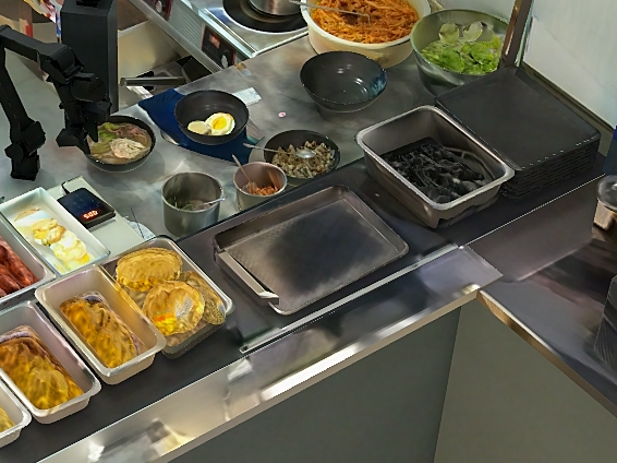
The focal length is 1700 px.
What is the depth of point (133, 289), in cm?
390.3
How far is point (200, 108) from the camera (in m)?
4.57
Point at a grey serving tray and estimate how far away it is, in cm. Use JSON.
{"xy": [288, 272], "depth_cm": 403.1}
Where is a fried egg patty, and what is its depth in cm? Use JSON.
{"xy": [184, 299], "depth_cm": 381.5}
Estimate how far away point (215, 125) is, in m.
4.54
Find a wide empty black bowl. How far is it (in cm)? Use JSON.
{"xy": [340, 70], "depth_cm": 470.7}
